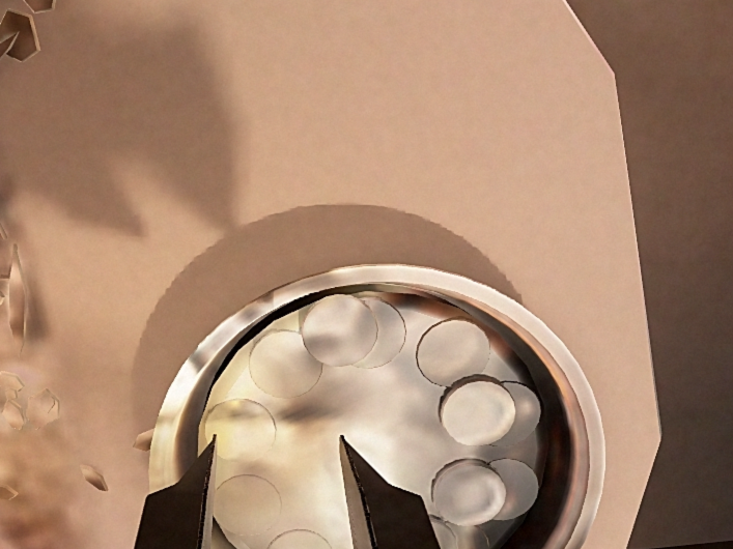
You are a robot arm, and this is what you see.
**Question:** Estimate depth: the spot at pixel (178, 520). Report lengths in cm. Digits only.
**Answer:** 12.9

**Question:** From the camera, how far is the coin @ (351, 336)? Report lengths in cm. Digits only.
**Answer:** 23.4

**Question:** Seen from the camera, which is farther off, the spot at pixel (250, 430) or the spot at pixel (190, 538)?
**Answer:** spot at pixel (250, 430)

